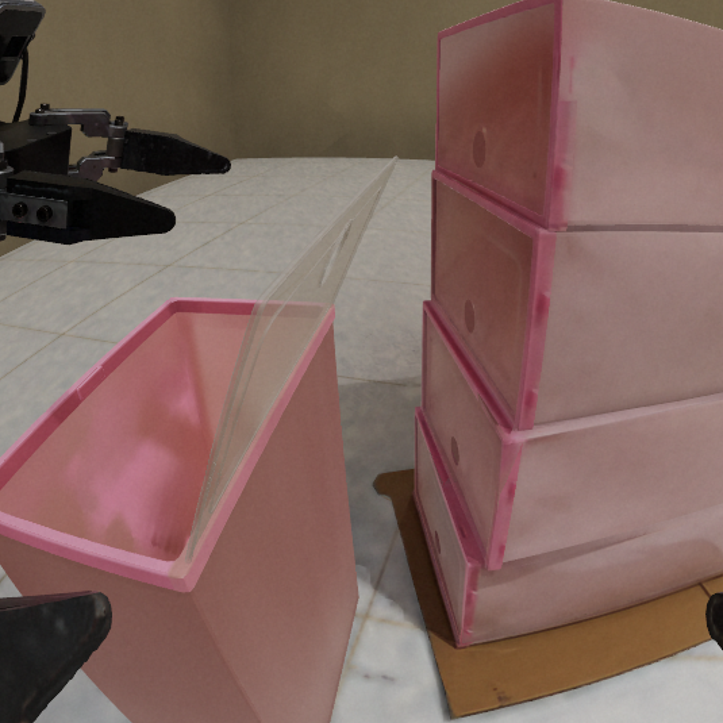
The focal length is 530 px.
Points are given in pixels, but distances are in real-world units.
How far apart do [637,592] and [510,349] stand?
30.2 cm

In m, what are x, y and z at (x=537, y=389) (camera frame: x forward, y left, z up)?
(0.274, -0.094, -0.015)

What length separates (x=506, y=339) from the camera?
29.5cm

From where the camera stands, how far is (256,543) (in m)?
0.213

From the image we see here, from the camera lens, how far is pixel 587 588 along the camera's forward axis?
384 mm

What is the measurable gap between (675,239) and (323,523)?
0.877ft

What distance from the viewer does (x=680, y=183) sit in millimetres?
227

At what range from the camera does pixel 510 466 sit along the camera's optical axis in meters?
0.293

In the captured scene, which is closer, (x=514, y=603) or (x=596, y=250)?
(x=596, y=250)

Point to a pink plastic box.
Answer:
(203, 580)

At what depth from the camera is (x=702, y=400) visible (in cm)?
29.7

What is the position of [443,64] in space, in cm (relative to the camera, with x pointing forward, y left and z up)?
(35.3, -5.8, 22.4)

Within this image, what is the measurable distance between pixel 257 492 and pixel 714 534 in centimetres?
40.9

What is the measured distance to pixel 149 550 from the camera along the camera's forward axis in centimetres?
32.0

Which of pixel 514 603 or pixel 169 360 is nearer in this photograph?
pixel 169 360

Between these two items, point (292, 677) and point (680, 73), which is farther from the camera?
point (292, 677)

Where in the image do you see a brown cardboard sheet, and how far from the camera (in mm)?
(643, 641), 378 mm

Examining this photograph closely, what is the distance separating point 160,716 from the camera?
24.7 cm

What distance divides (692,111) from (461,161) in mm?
166
